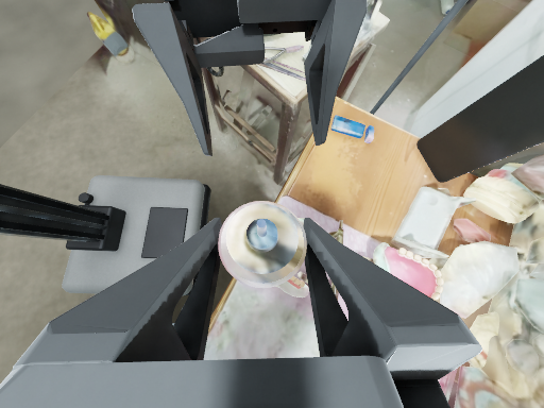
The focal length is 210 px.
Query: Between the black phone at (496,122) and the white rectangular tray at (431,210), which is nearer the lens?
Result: the black phone
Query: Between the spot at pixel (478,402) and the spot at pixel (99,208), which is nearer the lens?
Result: the spot at pixel (478,402)
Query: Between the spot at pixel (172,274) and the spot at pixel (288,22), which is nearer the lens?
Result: the spot at pixel (172,274)
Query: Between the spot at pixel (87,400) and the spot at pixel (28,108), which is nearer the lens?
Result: the spot at pixel (87,400)
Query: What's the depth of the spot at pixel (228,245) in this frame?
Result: 7.8 centimeters
